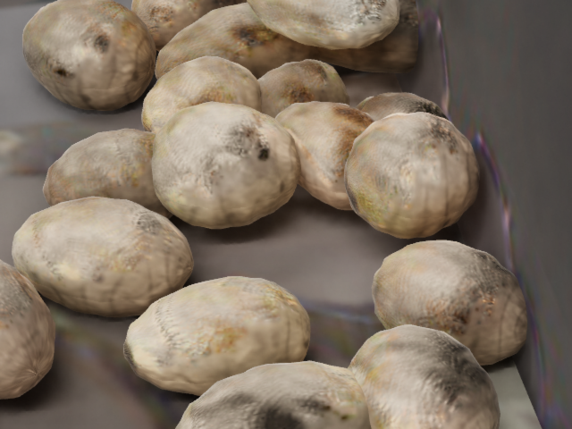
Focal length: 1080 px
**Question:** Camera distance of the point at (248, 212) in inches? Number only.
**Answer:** 14.5

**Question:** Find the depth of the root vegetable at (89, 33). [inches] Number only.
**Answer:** 16.6

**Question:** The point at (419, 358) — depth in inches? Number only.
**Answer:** 12.1

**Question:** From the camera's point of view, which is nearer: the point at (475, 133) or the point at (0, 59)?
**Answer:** point at (475, 133)

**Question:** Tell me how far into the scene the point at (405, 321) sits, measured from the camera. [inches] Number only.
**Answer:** 13.3

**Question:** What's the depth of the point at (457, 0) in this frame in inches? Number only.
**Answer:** 15.0

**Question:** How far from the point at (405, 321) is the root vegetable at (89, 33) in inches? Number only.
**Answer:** 6.9

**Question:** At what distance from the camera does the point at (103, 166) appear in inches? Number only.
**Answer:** 14.6

